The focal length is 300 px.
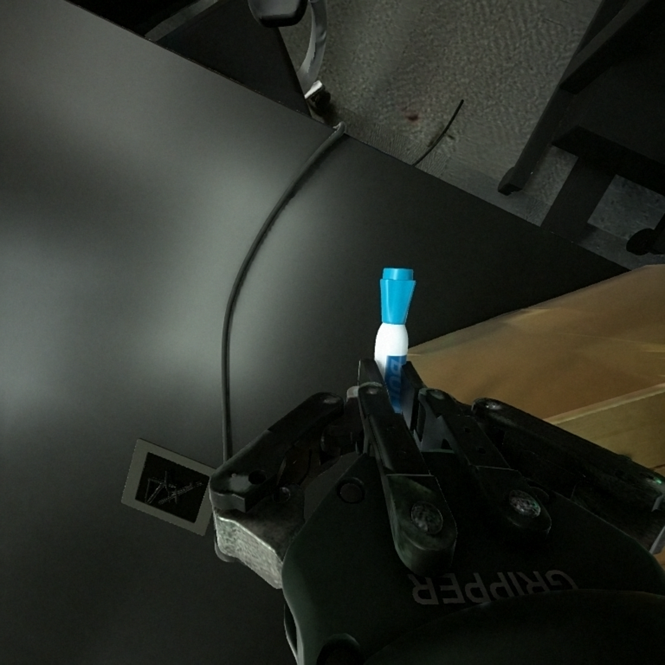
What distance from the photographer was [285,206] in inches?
16.76

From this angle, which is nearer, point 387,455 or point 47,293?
point 387,455

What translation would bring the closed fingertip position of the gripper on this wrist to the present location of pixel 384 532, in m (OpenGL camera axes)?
(-0.019, -0.022, 0.101)

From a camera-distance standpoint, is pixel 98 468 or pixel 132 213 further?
pixel 98 468

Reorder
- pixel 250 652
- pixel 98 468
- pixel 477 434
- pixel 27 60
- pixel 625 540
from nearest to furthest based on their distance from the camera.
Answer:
pixel 625 540
pixel 477 434
pixel 27 60
pixel 98 468
pixel 250 652

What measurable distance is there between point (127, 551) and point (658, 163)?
1530 millimetres

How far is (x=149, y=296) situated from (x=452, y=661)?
21.02 inches

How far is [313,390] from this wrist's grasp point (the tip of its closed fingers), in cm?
31.6

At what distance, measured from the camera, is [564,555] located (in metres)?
0.066

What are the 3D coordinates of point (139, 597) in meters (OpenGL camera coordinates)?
(-0.371, -0.512, -0.581)

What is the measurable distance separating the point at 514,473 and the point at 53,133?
0.658 m

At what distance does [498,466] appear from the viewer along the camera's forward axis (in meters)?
0.084

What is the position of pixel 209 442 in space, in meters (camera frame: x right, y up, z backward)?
(-0.205, -0.184, -0.505)

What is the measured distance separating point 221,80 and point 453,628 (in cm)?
54.8

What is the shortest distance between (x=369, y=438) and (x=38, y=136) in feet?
2.101

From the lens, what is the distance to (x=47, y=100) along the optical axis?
16.79 inches

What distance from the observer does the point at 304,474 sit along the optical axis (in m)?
0.106

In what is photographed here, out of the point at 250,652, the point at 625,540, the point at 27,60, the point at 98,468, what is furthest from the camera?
the point at 250,652

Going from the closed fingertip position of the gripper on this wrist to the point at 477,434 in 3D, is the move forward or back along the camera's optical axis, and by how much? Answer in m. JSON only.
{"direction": "back", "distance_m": 0.075}

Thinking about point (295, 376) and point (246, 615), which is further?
point (246, 615)

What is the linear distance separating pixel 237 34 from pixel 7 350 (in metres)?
0.772

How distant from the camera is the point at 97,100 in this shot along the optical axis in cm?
42.1

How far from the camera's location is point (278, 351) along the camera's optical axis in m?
0.466

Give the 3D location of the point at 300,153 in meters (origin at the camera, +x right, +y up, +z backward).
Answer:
(-0.043, 0.244, -0.411)

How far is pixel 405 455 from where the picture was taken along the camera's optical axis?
0.079 meters

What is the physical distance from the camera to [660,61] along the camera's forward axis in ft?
2.480

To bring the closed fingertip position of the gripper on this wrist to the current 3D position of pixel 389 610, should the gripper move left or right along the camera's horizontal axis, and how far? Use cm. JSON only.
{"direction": "left", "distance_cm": 2.0}
